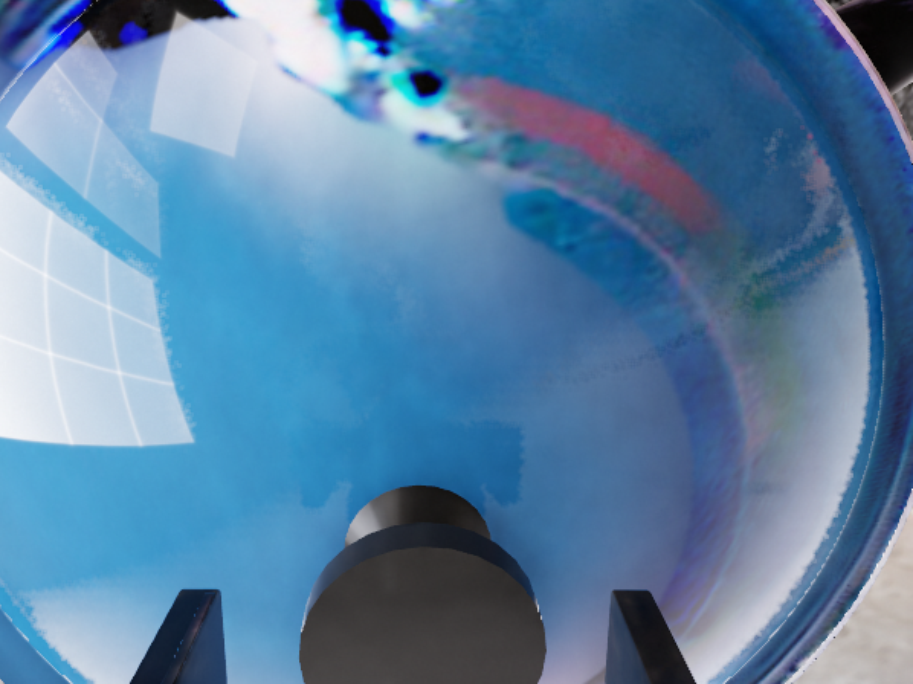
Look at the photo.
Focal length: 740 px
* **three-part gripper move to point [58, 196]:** 88mm to the left, 74mm up and 59mm forward
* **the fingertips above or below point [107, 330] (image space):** below
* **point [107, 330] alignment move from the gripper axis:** 73mm to the left and 44mm up
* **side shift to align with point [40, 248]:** 93mm to the left
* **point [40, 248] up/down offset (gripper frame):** 62mm up
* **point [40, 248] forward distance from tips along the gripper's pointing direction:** 57mm
